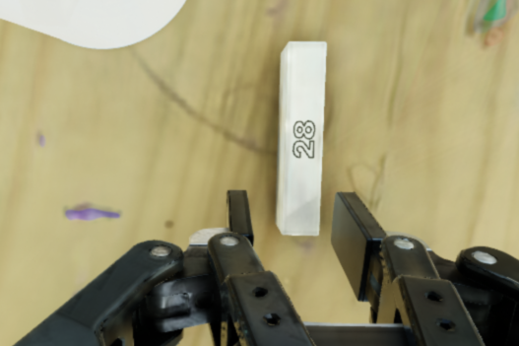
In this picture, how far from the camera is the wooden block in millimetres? 179 mm
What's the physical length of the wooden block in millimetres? 75 mm
